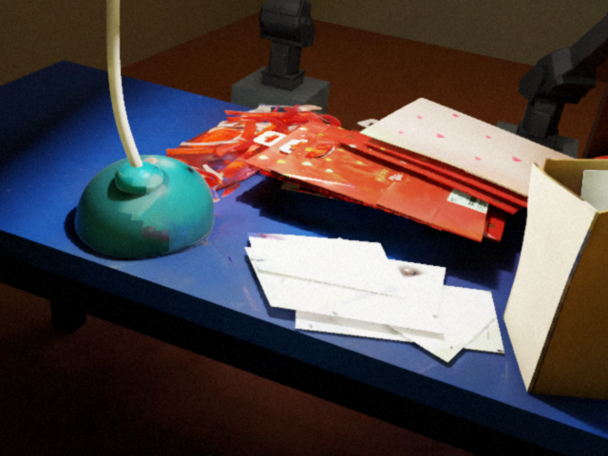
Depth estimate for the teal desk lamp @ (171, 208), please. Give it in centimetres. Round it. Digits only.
73

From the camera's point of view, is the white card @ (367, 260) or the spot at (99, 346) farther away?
spot at (99, 346)

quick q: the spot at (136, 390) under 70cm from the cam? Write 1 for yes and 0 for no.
0

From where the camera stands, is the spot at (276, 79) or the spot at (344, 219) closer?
spot at (344, 219)

